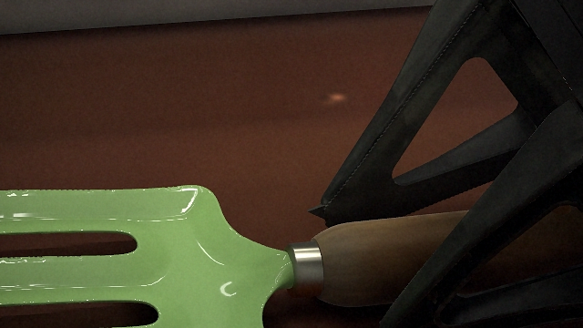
The depth of the spot at 203,210 is 53.8 cm.
The spot at 372,270 has a depth from the camera of 51.7 cm.
Measured in 3D, the distance from the spot at 104,82 to the spot at 137,38 is 2.8 cm.
The distance between the lens and the spot at 137,38 is 63.3 cm.
From where the picture was taken, the spot at 104,82 is about 61.1 cm away.
Taking depth into account, the spot at 136,285 and the spot at 173,72 are 12.0 cm apart.
In camera coordinates, the spot at 173,72 has a depth of 61.8 cm.
In this image, the depth of the spot at 410,128 is roughly 53.6 cm.
